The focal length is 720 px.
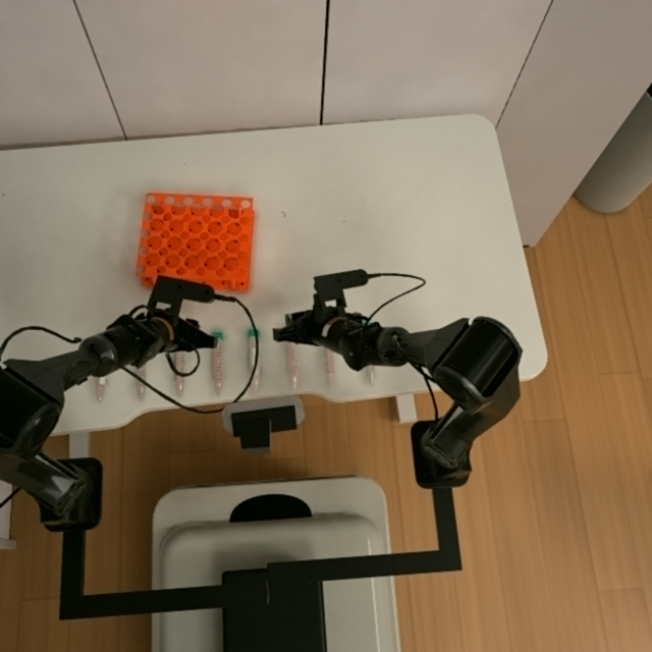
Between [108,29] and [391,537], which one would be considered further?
[391,537]

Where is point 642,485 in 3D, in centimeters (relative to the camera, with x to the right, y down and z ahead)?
(89.0, 44.9, 203.2)

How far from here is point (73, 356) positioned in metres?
0.914

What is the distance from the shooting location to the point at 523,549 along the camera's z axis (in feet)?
6.432

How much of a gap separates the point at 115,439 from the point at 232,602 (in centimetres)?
97.1

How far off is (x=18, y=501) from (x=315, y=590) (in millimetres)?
978

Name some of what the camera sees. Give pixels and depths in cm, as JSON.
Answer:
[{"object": "orange test tube rack", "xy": [221, 217], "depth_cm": 136.9}]

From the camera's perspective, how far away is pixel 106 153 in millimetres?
1470

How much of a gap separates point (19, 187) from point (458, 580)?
1442 millimetres

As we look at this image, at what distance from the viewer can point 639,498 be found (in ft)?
6.626

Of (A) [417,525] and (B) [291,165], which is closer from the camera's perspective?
(B) [291,165]

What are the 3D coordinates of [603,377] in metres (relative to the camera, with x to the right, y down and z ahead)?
(0.821, 0.152, 2.135)

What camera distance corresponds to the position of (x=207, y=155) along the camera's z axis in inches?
58.21

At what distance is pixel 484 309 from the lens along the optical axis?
1390 mm

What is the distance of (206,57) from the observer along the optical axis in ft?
4.314

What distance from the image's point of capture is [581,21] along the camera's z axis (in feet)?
4.291

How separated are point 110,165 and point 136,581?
1.086m

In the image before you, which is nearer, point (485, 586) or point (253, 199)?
point (253, 199)
